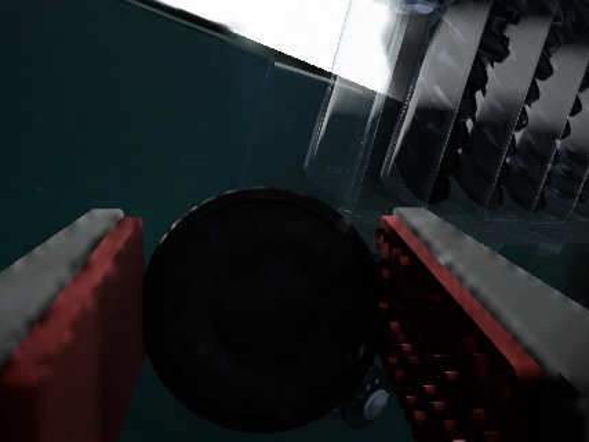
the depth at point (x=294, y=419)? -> Roughly 4.2 inches from the viewpoint.
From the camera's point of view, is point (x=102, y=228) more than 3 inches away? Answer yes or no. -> yes
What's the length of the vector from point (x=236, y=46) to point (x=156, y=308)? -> About 6.9 inches.
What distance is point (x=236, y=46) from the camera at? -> Roughly 10.4 inches.
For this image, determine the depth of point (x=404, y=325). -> About 3.5 inches.
